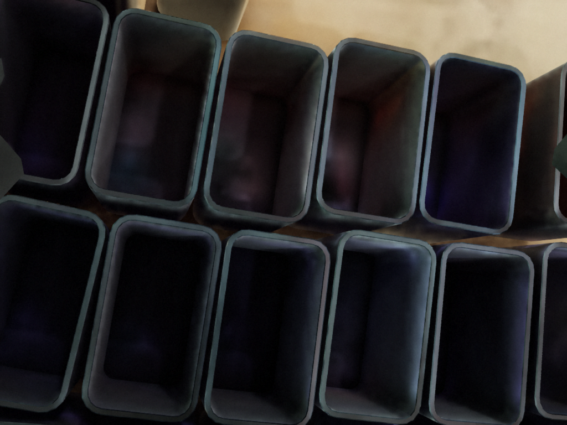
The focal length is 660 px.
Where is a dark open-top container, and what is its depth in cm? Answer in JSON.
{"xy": [152, 104], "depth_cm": 23.3}
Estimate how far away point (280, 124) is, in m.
0.241
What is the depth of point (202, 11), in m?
0.220
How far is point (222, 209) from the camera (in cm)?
18.2
